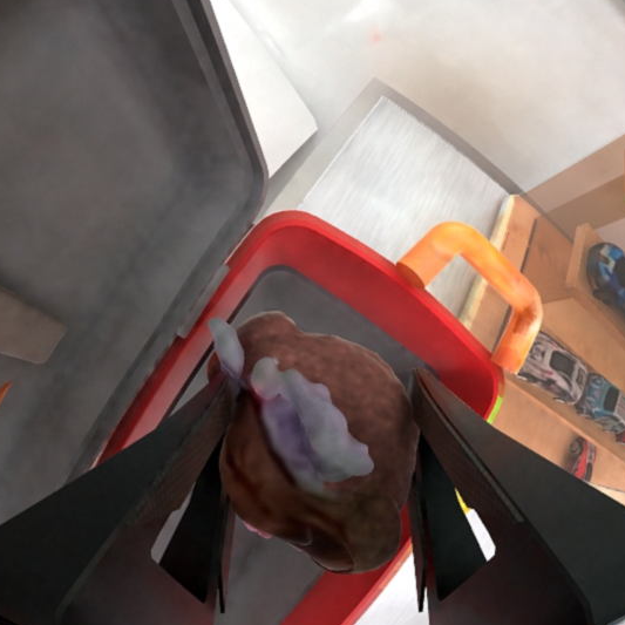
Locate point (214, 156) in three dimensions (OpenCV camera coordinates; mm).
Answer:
(-29, -47, 101)

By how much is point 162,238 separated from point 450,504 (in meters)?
0.109

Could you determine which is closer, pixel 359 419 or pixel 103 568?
pixel 103 568

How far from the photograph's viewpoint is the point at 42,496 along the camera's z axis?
0.085 meters

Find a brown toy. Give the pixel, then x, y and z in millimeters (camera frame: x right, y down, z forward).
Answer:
(357, 445), at (9, 26, 70)

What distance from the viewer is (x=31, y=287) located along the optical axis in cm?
7.5

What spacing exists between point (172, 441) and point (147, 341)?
1.83 inches

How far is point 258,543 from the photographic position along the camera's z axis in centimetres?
19.3

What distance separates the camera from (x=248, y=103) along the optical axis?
18.62 inches

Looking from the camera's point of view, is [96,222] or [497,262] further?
[497,262]

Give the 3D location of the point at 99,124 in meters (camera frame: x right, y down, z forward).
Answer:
(-0.052, -0.045, 0.071)

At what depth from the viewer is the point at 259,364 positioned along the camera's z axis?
79 mm

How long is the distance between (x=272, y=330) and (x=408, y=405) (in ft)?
0.124

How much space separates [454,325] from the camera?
0.122 meters

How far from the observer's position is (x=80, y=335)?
9.6 cm

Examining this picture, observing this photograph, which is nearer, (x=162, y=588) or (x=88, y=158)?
(x=162, y=588)

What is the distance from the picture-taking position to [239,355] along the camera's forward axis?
0.080m
